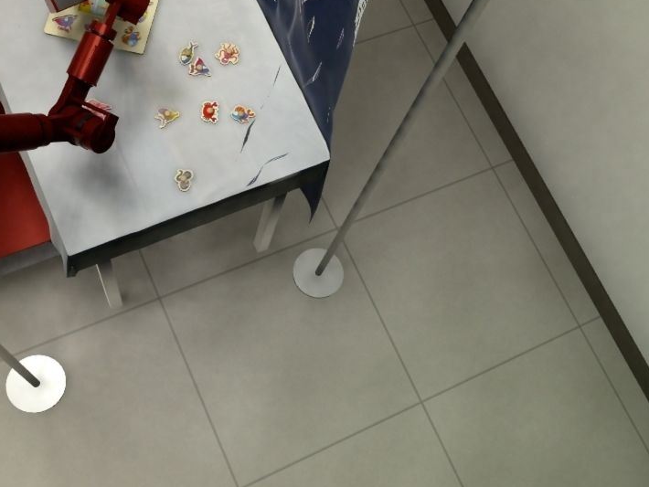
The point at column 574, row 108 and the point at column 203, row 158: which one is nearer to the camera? The point at column 203, row 158
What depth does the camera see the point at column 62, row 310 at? 7.4ft
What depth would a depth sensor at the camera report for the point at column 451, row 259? 8.3ft
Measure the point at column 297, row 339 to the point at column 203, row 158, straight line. 2.7ft
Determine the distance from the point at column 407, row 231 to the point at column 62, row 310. 3.6ft
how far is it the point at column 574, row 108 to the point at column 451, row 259 2.0ft
